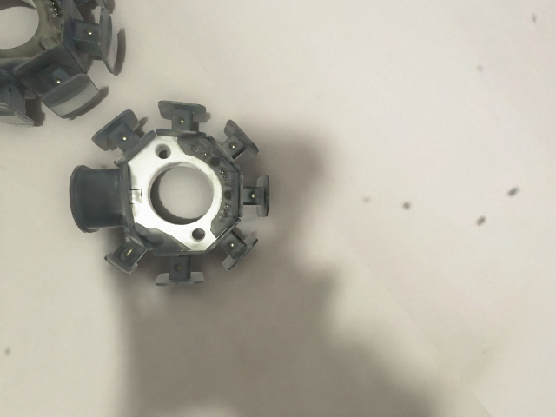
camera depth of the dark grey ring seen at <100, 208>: 12.0 centimetres
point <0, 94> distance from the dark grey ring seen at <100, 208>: 6.2 centimetres
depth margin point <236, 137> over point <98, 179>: 2.3 centimetres
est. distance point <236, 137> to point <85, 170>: 6.7 centimetres
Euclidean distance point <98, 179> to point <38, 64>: 5.3 centimetres
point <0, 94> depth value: 11.9 centimetres
